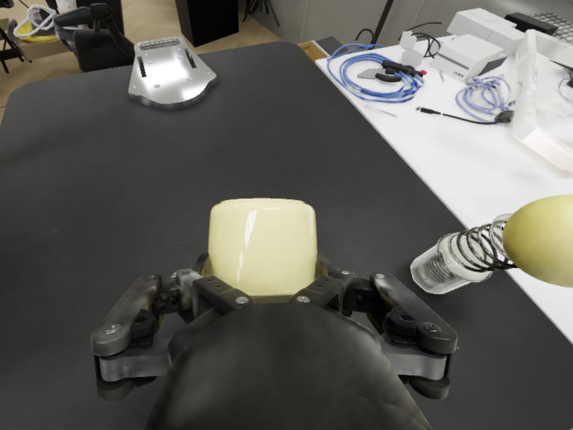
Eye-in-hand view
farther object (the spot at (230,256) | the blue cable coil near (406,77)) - The blue cable coil near (406,77).
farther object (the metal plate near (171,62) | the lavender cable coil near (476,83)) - The lavender cable coil.
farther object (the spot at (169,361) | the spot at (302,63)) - The spot at (302,63).
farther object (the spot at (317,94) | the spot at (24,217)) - The spot at (317,94).
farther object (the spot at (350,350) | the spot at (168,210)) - The spot at (168,210).
